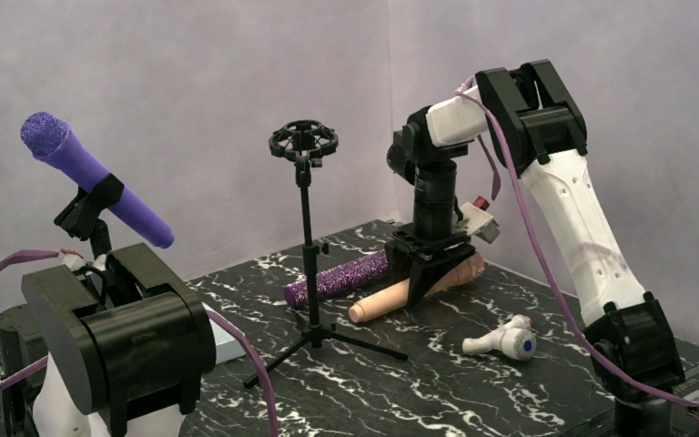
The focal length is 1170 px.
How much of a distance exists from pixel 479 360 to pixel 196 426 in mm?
377

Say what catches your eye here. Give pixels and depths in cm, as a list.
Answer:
- purple microphone [49,139]: 121.8 cm
- white plastic pipe fitting [516,331]: 149.3 cm
- peach microphone [397,299]: 165.5 cm

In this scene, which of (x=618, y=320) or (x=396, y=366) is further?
(x=396, y=366)

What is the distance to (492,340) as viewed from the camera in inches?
59.96

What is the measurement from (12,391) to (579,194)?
2.133 feet

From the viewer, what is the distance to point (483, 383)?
145.5 cm

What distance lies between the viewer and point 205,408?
1441 millimetres

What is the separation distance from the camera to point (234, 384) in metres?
1.49

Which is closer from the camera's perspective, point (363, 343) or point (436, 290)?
point (363, 343)

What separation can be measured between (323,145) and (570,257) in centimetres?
37.3

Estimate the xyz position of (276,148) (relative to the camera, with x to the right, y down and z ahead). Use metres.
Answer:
(-0.095, -0.090, 1.510)

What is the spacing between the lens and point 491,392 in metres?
1.43

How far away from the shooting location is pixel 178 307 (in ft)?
2.56

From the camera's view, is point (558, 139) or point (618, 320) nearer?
point (618, 320)

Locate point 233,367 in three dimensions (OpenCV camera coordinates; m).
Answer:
(-0.153, 0.197, 1.539)

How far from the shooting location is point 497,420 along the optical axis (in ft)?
4.50

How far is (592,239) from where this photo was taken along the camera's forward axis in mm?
1289

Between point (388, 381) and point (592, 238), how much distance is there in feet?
1.12
